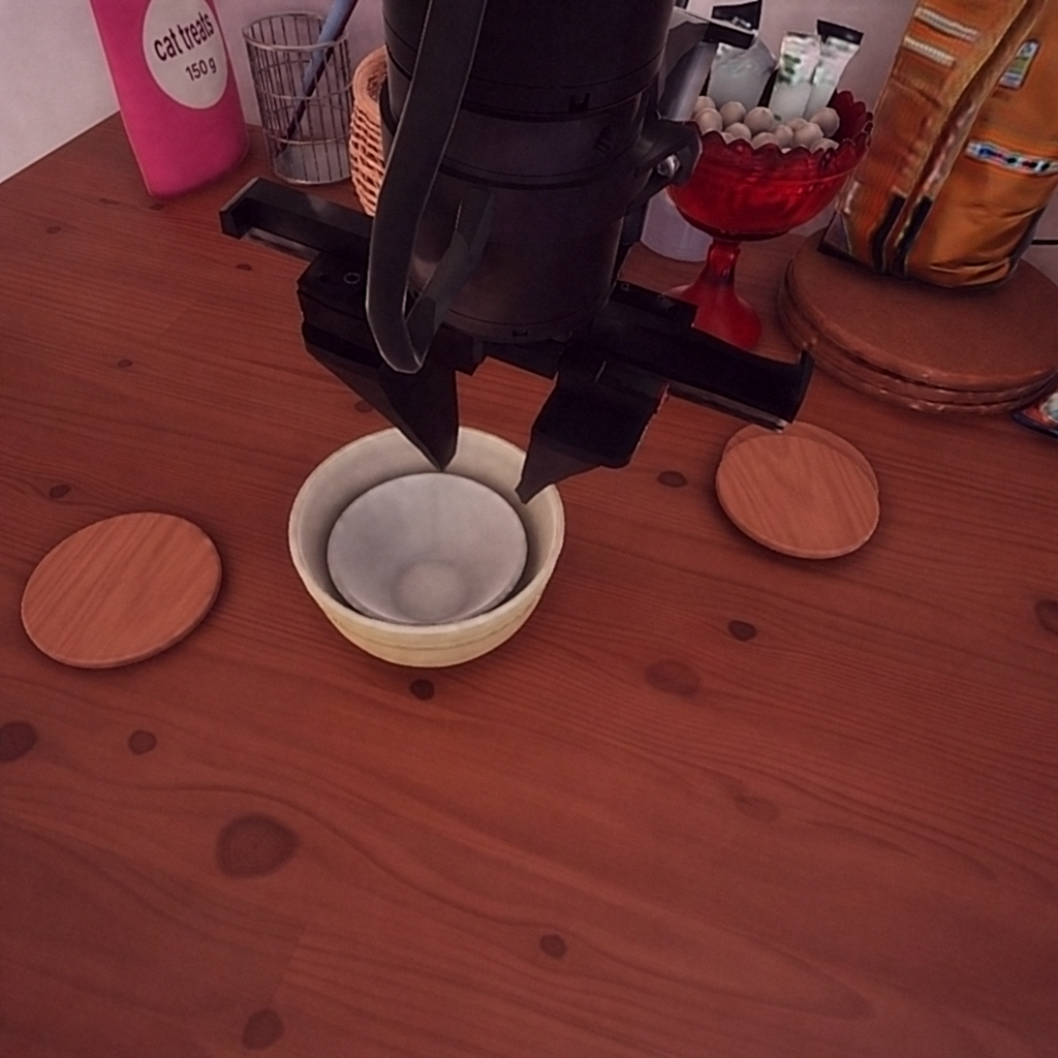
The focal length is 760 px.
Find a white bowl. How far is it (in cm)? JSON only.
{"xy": [476, 541], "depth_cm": 36.8}
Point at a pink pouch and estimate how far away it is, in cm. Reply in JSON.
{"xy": [201, 145], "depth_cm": 59.3}
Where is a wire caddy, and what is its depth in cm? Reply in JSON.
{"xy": [311, 172], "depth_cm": 63.0}
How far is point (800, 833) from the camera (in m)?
0.31
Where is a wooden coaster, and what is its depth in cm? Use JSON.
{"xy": [162, 571], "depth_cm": 36.5}
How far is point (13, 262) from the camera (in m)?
0.53
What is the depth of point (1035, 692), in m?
0.36
